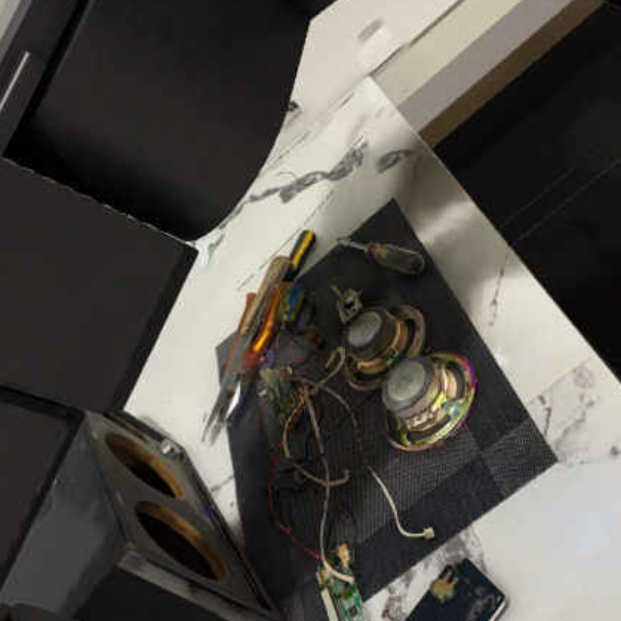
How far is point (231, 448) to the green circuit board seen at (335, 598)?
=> 23.5 centimeters
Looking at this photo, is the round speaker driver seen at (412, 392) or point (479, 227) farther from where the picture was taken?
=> point (479, 227)
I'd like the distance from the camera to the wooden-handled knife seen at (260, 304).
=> 85.3 centimeters
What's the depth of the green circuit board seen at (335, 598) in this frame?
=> 58.4 centimeters
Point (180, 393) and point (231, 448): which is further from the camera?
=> point (180, 393)
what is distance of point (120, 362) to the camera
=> 32.1 centimeters
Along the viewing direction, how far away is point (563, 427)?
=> 53.9 centimeters
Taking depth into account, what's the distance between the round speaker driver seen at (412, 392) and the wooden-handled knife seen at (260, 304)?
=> 28.8 centimeters
